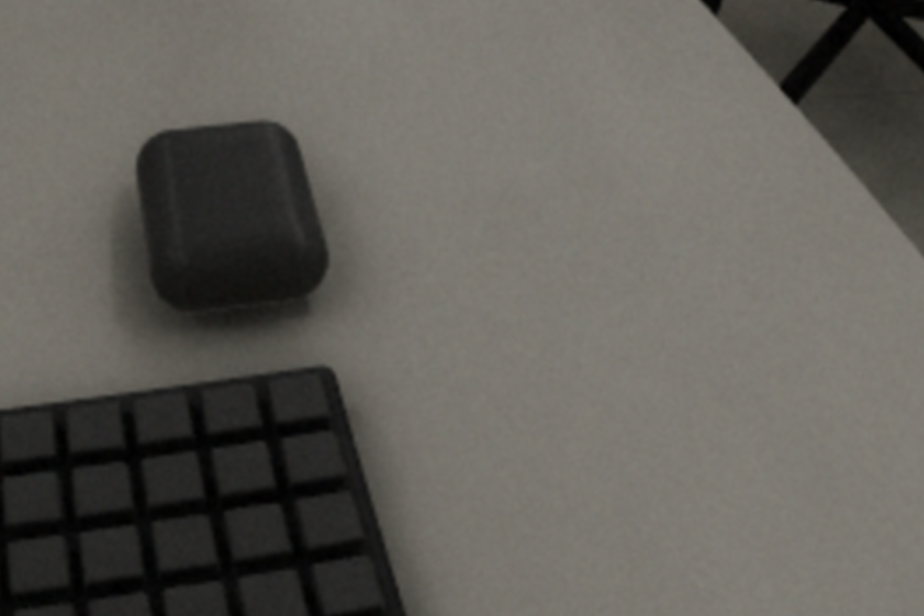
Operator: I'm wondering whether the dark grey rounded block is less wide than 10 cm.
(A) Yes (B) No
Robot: (A)
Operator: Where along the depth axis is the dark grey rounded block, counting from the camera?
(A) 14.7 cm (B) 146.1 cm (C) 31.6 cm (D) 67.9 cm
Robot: (C)
